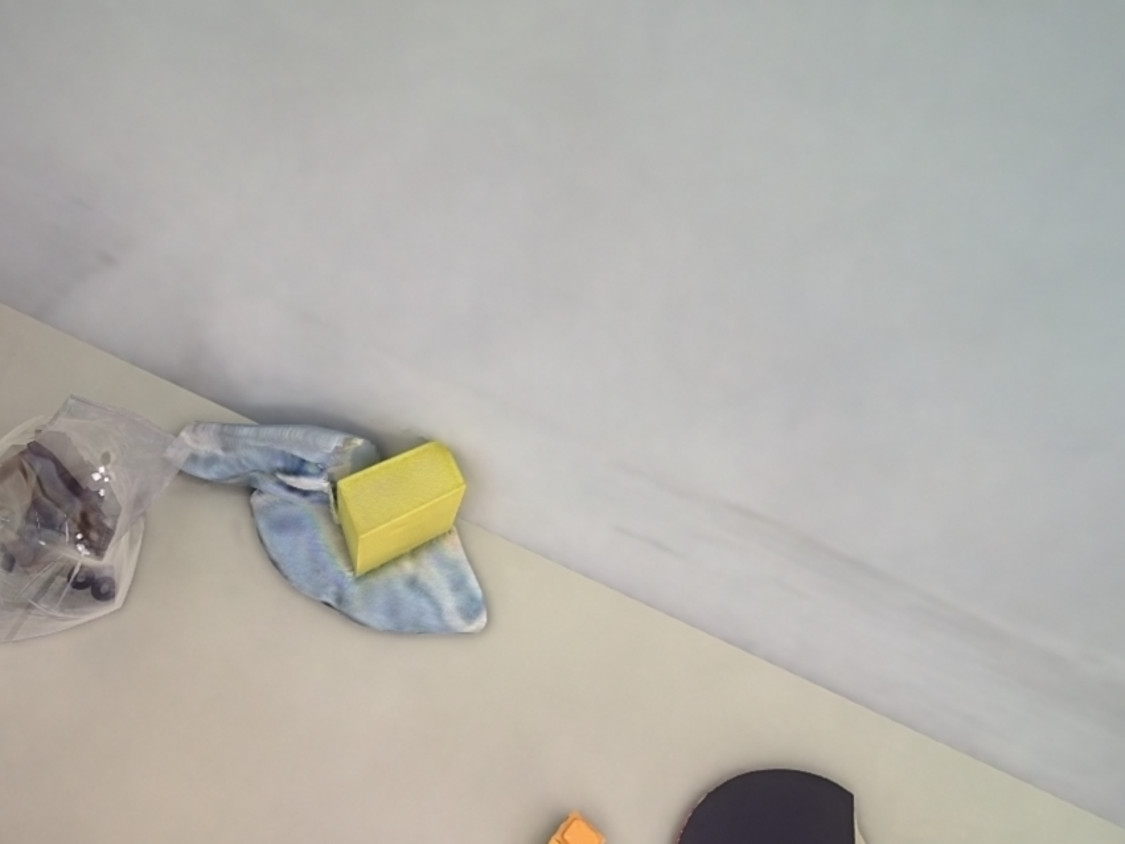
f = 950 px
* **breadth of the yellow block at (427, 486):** 12 centimetres
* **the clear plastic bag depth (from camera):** 69 centimetres
